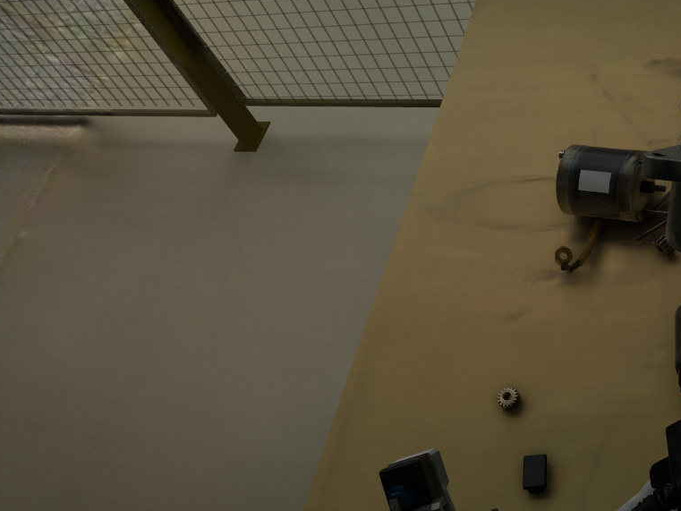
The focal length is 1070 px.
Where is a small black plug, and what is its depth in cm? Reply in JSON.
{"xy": [538, 474], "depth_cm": 92.3}
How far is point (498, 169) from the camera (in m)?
1.166
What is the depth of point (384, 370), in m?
1.064
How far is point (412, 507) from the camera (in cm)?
67.8
